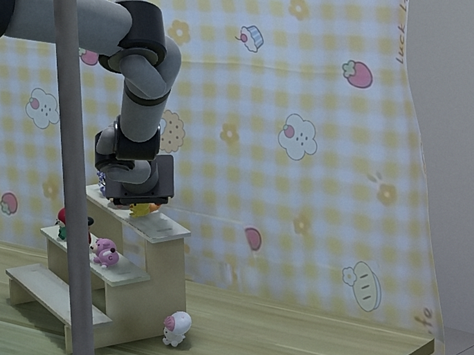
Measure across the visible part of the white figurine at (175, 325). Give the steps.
Actual size ≈ 5.5 cm
Edges: (167, 344), (183, 311)
Size in pixels = √((183 − 167)² + (344 − 311)²) = 37 px
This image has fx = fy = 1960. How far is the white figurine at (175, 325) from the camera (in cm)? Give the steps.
Distance = focal length × actual size ÷ size in pixels = 1960 × 5.5 ÷ 37 = 291.4 cm
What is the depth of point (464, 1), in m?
4.67
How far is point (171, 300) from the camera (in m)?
2.96
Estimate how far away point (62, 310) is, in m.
2.96
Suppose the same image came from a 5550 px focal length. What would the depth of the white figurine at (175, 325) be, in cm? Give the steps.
Distance = focal length × actual size ÷ size in pixels = 5550 × 5.5 ÷ 37 = 825.0 cm
